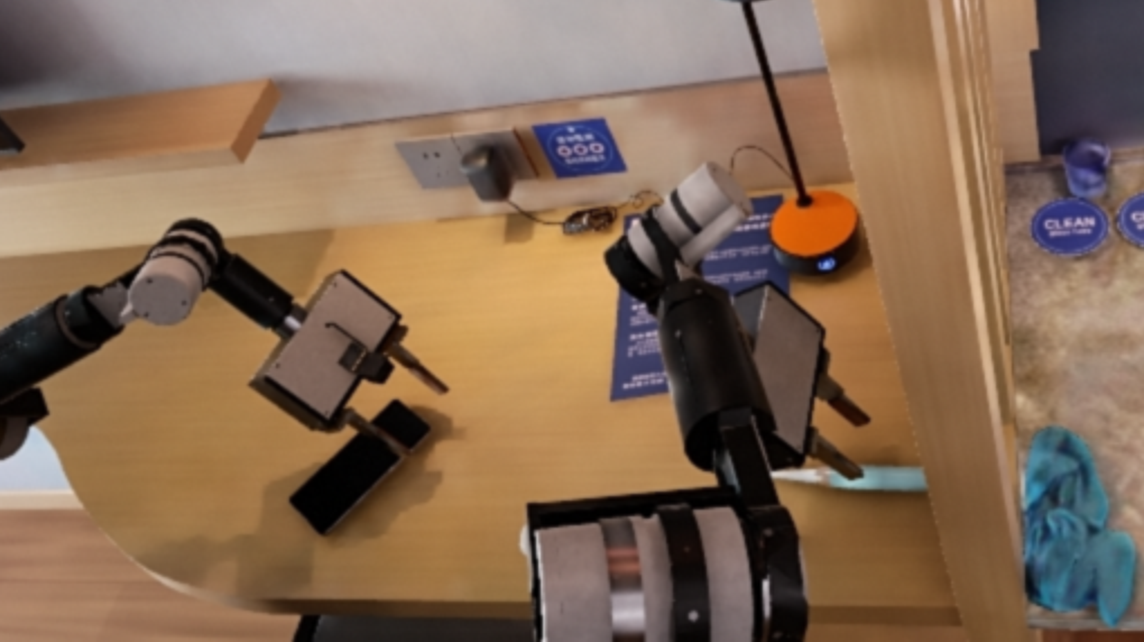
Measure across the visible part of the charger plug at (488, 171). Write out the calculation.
True size ≈ 8.7 cm
Opposite edges: (471, 139), (505, 202)
Size in the image = √((505 − 471)² + (202 − 139)²) = 72 px
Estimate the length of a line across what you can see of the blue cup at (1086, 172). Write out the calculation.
True size ≈ 7.0 cm
Opposite edges: (1086, 137), (1086, 199)
Size in the image = 199 − 137 = 62 px
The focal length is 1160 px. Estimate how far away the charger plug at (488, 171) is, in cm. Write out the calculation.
Depth = focal length × true size ÷ size in the image = 1160 × 8.7 ÷ 72 = 140.2 cm
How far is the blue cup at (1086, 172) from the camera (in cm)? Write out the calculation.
Depth = focal length × true size ÷ size in the image = 1160 × 7.0 ÷ 62 = 131.0 cm
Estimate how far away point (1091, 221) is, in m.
1.28
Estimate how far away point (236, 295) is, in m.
1.15
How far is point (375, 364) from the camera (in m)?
1.19
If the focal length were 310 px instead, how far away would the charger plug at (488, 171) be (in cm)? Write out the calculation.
Depth = focal length × true size ÷ size in the image = 310 × 8.7 ÷ 72 = 37.5 cm
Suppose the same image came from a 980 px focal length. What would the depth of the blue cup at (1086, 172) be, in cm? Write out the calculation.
Depth = focal length × true size ÷ size in the image = 980 × 7.0 ÷ 62 = 110.6 cm
